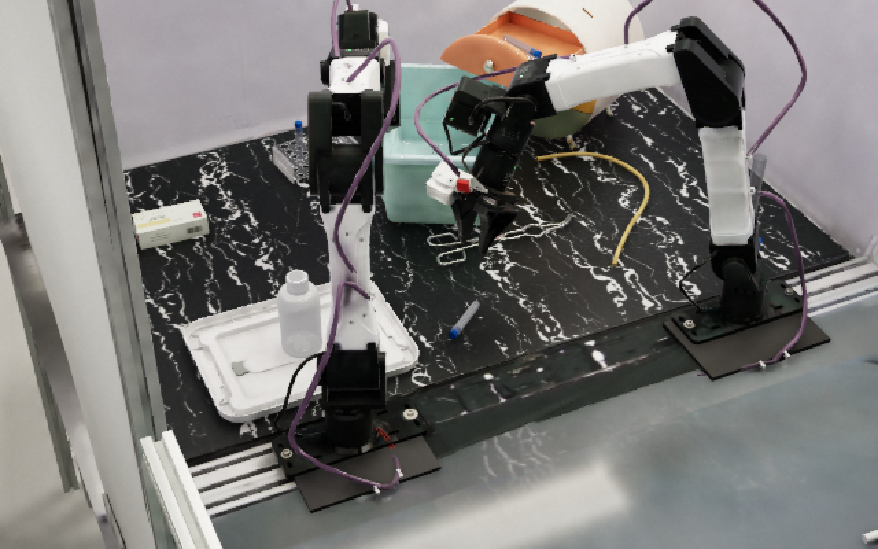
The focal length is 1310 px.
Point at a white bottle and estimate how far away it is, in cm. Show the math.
Location: (309, 339)
Edge pixels: (278, 316), (320, 312)
Span in the image = sqrt((320 - 278)**2 + (316 - 312)**2) = 42 px
Physical span ~ 5.9 cm
Distance from the camera = focal length * physical span / span in the image = 1310 * 5.9 / 42 = 184.0 cm
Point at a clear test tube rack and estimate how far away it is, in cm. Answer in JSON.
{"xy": [279, 161], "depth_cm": 222.3}
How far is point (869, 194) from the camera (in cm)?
200.2
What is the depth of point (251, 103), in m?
2.290
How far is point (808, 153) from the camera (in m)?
2.106
